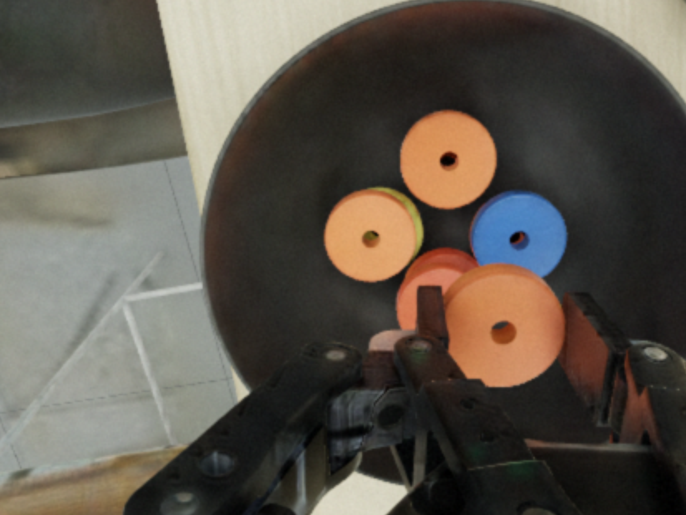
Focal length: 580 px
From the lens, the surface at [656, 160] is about 0.196 m away.
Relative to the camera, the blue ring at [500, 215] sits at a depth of 0.223 m.
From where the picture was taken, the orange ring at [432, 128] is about 0.214 m away.
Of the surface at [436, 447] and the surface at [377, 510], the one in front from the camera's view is the surface at [436, 447].
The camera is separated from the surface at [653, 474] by 0.089 m.
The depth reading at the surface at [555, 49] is 0.190 m.
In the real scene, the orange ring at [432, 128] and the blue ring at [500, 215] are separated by 0.043 m, point to point.
